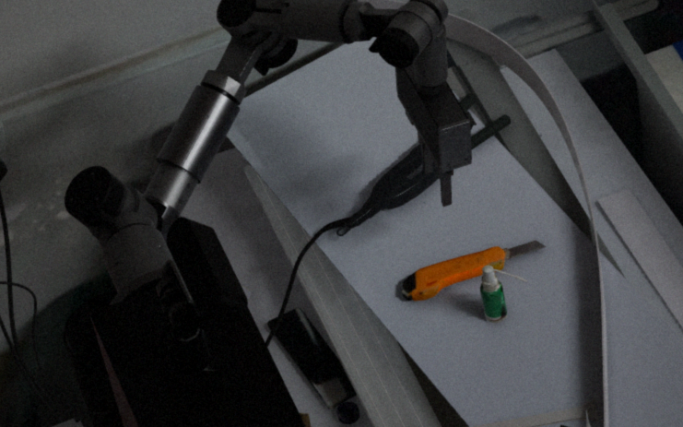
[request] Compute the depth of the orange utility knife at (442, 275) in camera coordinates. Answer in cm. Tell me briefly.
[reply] The depth is 449 cm.
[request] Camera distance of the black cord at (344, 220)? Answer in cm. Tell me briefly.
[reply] Somewhere near 458 cm.
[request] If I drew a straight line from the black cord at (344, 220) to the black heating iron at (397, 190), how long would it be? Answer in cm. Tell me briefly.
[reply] It comes to 9 cm.
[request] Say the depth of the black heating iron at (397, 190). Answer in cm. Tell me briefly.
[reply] About 460 cm from the camera.
